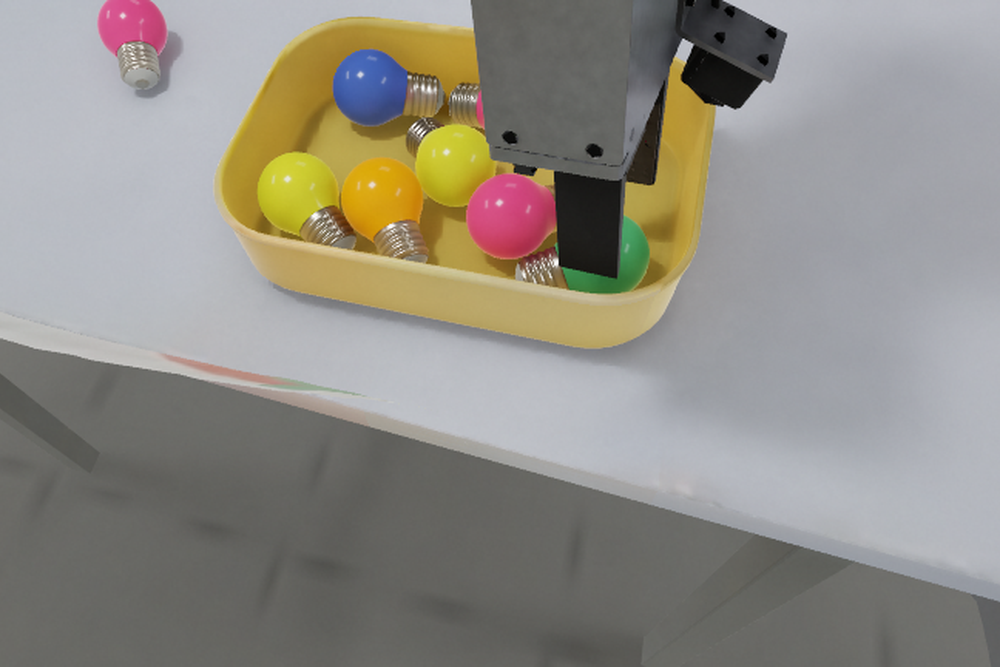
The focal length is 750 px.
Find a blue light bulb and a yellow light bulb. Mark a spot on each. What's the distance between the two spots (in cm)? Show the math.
Blue light bulb: pixel (363, 91), depth ≈ 42.2 cm
Yellow light bulb: pixel (310, 210), depth ≈ 38.8 cm
Offset in the image plane ≈ 7.7 cm
Depth offset = 42.2 - 38.8 = 3.4 cm
Total distance = √(offset in the image plane² + depth offset²) = √(7.7² + 3.4²) = 8.4 cm
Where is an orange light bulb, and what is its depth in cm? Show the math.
Position in the image: (380, 216)
Opposite edges: (345, 216), (422, 208)
Apparent size = √((422 - 345)² + (216 - 208)²) = 77 px
Physical size ≈ 4.0 cm
Depth = focal length × physical size / apparent size = 750 × 4.0 / 77 = 39.0 cm
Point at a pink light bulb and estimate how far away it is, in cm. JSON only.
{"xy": [511, 233], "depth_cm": 36.5}
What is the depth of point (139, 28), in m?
0.478
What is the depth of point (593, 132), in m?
0.217
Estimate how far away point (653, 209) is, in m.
0.404
